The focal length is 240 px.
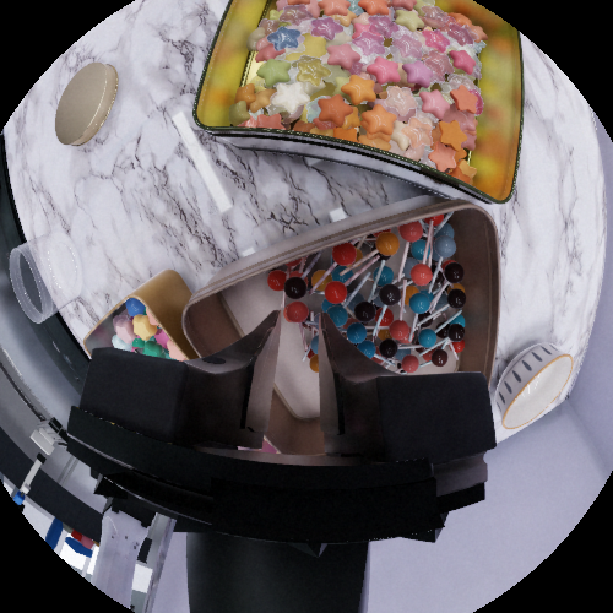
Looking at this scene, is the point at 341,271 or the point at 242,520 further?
the point at 341,271

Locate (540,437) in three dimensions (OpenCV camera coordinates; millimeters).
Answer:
(486, 271, 276)

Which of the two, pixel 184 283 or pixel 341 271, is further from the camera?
pixel 184 283

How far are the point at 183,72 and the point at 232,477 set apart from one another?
0.220 metres

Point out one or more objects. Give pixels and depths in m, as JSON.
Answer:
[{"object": "clear round jar", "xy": [45, 258], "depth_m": 0.121}, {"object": "lollipop", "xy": [298, 310], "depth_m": 0.151}, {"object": "white round container", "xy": [519, 376], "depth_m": 0.168}, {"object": "jelly star", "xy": [367, 47], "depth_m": 0.076}]

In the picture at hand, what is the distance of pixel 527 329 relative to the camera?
18.6 centimetres

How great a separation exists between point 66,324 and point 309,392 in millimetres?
328

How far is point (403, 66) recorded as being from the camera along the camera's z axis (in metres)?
0.083

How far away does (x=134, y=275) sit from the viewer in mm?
174

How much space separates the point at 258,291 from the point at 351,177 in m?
0.104

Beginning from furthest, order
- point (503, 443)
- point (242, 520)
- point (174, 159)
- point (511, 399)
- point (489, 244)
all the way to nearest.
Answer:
point (503, 443) → point (511, 399) → point (174, 159) → point (489, 244) → point (242, 520)

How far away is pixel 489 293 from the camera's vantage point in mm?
121

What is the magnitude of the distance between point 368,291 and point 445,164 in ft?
0.344

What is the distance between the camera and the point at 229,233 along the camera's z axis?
15.8 centimetres

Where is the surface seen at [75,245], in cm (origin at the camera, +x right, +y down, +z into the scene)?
(-23.5, -6.2, 15.9)

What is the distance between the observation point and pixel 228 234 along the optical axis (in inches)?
6.24

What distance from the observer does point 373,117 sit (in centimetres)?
9.8

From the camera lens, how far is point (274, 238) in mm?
159
